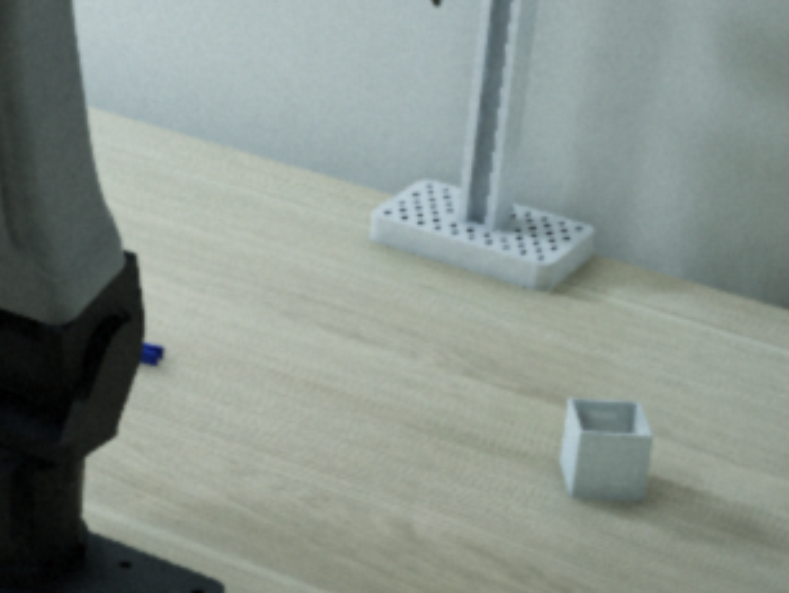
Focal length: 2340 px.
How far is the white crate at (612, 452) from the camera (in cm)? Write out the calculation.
True size ≈ 5.5 cm
Opposite edges: (603, 499), (608, 399)
Apparent size = √((608 - 603)² + (499 - 399)²) = 100 px
Depth = focal length × true size / apparent size = 2340 × 5.5 / 100 = 128.7 cm
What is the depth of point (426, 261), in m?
1.495
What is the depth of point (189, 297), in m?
1.412
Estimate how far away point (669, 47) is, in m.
1.504
